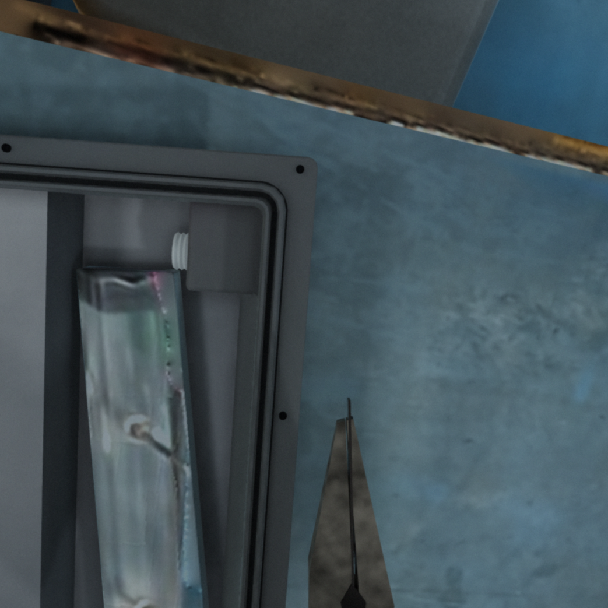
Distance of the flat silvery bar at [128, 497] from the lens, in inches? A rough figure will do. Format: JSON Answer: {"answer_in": 8}
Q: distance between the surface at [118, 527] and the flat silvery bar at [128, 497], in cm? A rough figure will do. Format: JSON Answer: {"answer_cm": 1}
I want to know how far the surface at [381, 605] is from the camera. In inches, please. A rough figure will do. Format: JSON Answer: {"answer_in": 6}
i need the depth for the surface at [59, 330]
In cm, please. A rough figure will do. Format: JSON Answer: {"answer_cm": 19}
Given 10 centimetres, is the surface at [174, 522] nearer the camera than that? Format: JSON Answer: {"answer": false}
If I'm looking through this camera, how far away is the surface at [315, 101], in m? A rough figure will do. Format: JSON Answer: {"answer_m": 0.22}
